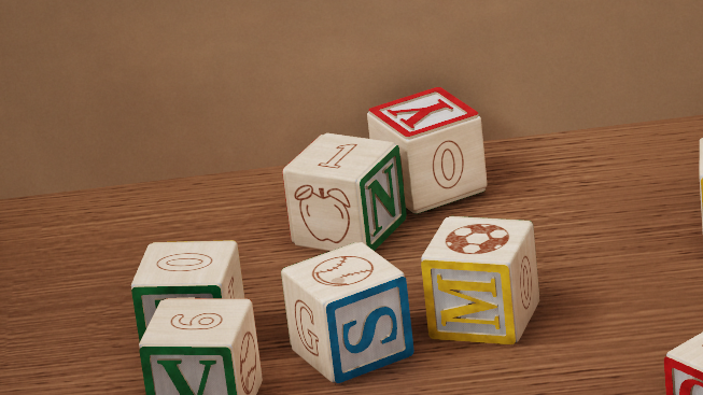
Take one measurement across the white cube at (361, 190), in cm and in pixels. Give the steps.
Actual size ≈ 4.1 cm
Edge pixels: (285, 199), (403, 186)
Size in the image = √((403 − 285)² + (199 − 186)²) = 119 px
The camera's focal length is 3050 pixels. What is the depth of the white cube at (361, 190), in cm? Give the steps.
Distance from the camera = focal length × actual size ÷ size in the image = 3050 × 4.1 ÷ 119 = 105.1 cm
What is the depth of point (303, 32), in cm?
107.2
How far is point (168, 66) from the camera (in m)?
1.074
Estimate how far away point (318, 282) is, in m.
0.950
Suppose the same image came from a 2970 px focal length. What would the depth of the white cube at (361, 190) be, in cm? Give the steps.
Distance from the camera = focal length × actual size ÷ size in the image = 2970 × 4.1 ÷ 119 = 102.3 cm
